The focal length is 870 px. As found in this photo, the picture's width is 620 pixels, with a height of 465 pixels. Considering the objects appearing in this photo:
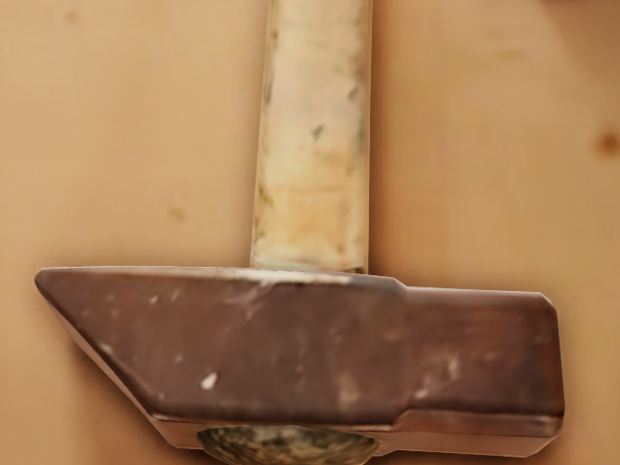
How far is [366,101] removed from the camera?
0.127 m

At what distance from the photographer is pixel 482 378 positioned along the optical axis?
0.108 m

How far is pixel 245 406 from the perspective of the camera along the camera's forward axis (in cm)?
10.6

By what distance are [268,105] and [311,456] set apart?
0.049 metres

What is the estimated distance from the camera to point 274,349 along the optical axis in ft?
0.356

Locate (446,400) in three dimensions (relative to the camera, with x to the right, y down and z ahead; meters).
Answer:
(0.016, 0.020, 0.106)

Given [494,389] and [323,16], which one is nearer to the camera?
[494,389]

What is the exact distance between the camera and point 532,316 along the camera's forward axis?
11.1 centimetres

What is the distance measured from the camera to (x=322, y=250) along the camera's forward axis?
116 mm

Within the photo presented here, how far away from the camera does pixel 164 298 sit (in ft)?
0.366

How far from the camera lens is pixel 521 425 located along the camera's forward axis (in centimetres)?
10.7

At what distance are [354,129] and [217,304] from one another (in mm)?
32

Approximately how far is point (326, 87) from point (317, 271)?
2.9cm

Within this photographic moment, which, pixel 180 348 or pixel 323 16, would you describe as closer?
pixel 180 348

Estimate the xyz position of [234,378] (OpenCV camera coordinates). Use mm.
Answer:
(-9, 18, 107)

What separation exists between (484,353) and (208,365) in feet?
0.112
